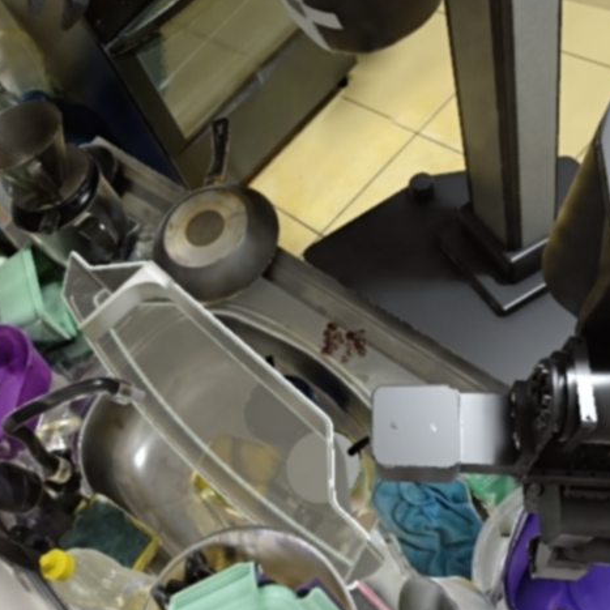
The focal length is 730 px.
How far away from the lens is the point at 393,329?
0.950m

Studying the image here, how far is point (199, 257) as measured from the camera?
1044 millimetres

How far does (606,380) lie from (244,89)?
1.814 m

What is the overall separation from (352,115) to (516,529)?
6.062 feet

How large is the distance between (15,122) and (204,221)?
31.8 cm

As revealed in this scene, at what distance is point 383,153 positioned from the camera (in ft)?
7.190

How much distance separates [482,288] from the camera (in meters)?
1.514

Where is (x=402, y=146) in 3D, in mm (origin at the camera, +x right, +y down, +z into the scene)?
(275, -458, 2184)

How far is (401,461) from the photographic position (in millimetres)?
384

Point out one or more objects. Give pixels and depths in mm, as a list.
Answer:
- translucent plastic tray (255, 457): 914 mm

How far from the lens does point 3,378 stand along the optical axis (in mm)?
1031

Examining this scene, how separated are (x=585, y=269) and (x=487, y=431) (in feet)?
0.308

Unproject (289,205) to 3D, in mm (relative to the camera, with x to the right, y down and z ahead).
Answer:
(-54, -293, 2186)

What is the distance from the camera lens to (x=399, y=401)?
40.0cm

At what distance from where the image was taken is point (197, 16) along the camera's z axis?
1767 millimetres
